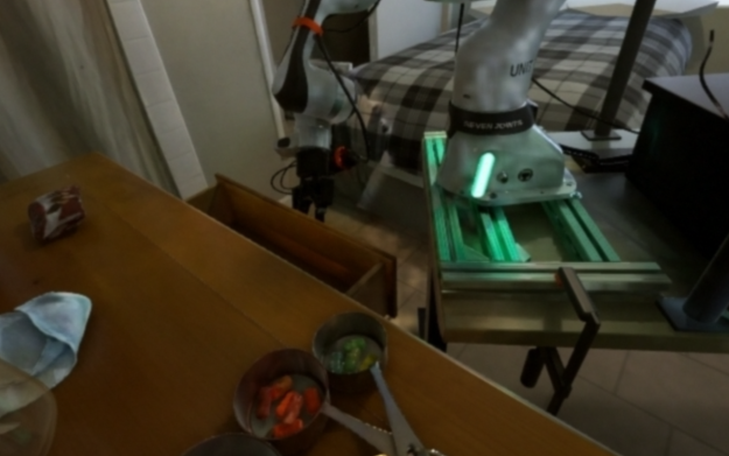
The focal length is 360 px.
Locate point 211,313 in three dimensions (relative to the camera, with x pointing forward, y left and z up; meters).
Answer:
(0.372, 0.162, -0.090)

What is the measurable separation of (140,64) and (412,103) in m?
1.031

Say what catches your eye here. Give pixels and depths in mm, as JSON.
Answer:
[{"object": "snack wrapper", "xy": [49, 218], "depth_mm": 488}]

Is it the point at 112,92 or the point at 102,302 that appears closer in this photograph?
the point at 102,302

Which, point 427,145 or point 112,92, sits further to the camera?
point 112,92

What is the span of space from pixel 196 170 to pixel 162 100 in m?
0.319

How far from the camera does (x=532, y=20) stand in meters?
0.470

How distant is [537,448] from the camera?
0.259 m

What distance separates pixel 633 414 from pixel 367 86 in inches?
59.59

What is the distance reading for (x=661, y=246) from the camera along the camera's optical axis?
0.558m

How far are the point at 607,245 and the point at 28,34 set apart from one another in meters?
1.432

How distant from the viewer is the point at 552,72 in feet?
4.552

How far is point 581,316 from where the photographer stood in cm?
39.9

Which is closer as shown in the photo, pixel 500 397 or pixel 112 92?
pixel 500 397

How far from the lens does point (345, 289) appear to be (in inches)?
28.47

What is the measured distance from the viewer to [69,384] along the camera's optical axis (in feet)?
1.027

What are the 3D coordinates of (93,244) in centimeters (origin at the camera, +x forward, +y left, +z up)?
(48.1, 37.7, -2.3)

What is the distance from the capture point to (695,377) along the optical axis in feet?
3.924
